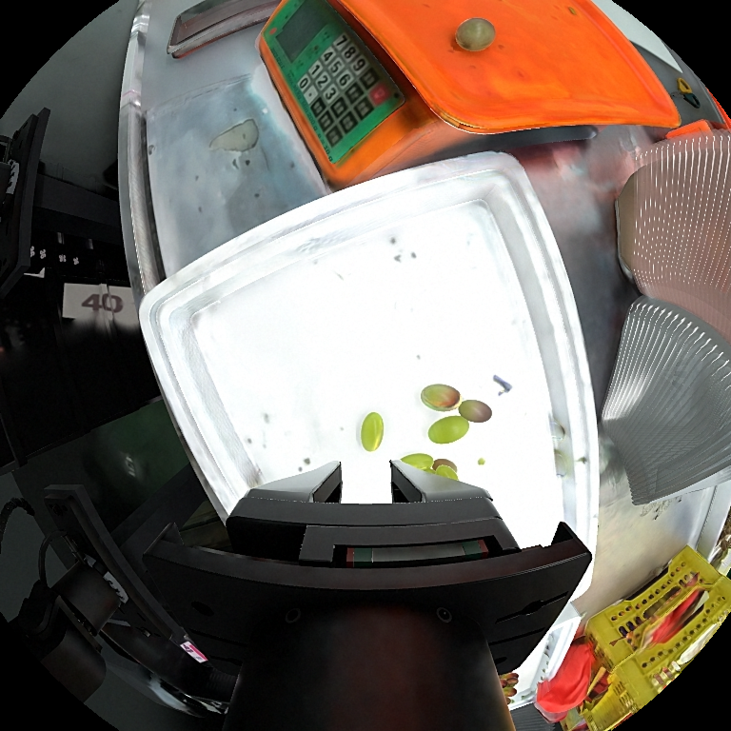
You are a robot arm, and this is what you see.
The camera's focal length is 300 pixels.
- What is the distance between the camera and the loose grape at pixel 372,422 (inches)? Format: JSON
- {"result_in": 8.4}
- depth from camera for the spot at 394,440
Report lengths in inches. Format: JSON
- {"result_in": 9.0}
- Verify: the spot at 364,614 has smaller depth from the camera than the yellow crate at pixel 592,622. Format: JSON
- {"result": true}
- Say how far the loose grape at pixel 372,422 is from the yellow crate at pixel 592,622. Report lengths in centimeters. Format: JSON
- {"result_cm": 59.4}
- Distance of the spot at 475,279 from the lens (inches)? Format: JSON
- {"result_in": 8.3}
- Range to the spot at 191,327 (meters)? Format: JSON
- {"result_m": 0.213}
